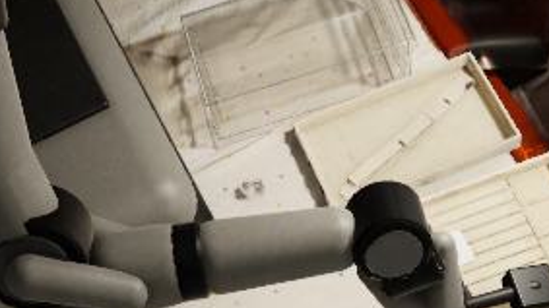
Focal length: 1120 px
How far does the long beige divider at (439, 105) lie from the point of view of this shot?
1.30 m
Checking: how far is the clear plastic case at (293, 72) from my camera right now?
1.27 m
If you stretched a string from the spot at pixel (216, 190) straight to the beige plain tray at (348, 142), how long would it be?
0.16 m
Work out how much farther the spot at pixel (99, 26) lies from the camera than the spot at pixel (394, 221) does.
0.35 m
